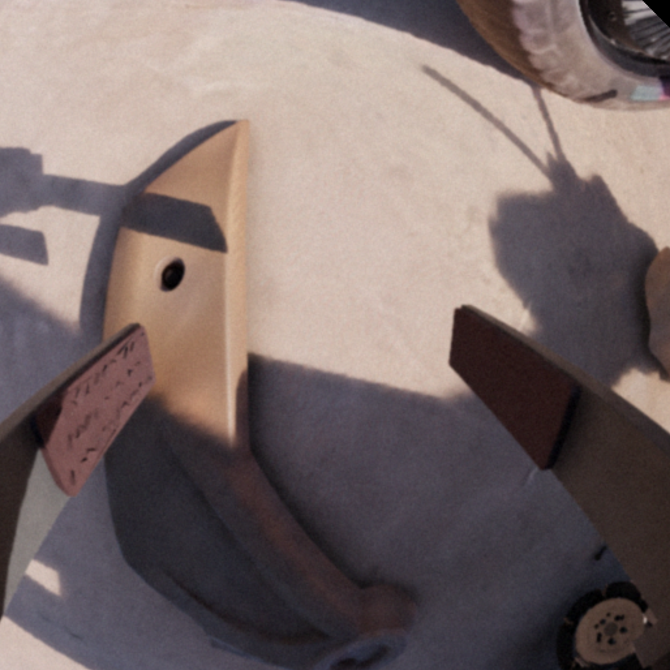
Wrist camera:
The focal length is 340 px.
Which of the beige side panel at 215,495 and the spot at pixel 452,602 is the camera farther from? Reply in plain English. I'd go with the spot at pixel 452,602.
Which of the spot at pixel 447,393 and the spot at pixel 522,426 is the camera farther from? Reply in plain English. I'd go with the spot at pixel 447,393.
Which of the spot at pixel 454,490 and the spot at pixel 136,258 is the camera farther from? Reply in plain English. I'd go with the spot at pixel 454,490.
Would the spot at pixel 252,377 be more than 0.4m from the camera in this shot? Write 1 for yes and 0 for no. 0
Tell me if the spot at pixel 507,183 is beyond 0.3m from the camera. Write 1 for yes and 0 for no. 0
